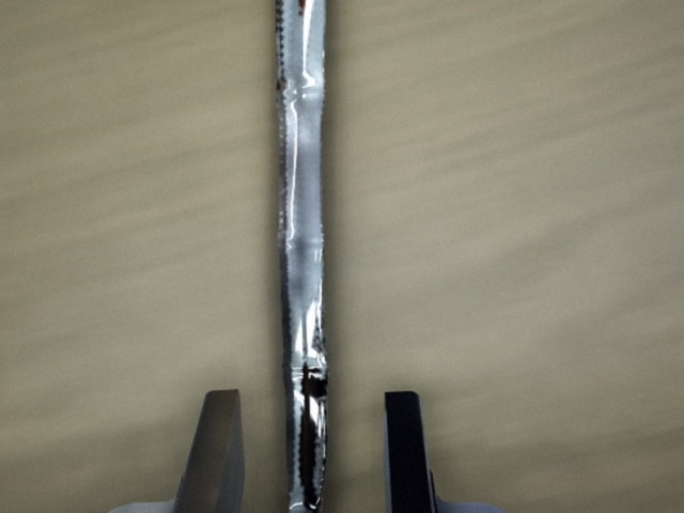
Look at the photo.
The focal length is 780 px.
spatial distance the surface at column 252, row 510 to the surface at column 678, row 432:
9.4 centimeters.
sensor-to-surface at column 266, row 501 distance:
16.9 centimeters.
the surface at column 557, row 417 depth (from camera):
16.9 centimeters.
